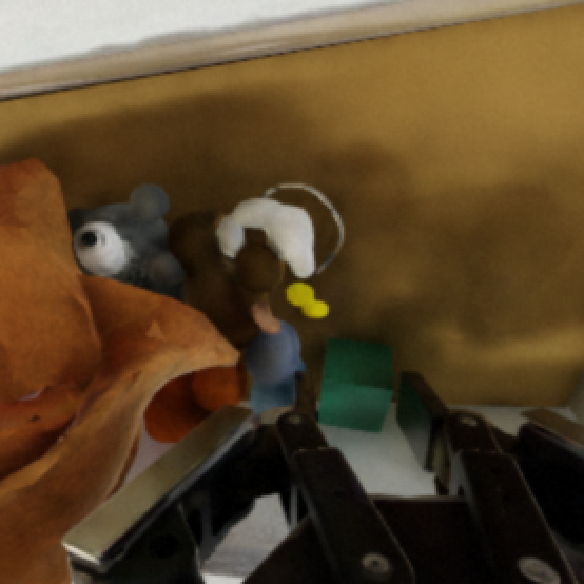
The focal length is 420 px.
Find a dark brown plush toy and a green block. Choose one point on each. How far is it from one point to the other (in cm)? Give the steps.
Dark brown plush toy: at (211, 279), depth ≈ 14.5 cm
Green block: at (363, 372), depth ≈ 17.8 cm
Difference in the image plane ≈ 7.0 cm
Depth difference = 17.8 − 14.5 = 3.3 cm
Distance = √(difference in the image plane² + depth difference²) = √(7.0² + 3.3²) = 7.7 cm
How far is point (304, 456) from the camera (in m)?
0.10
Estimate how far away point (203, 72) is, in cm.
14.0
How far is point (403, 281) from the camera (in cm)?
17.0
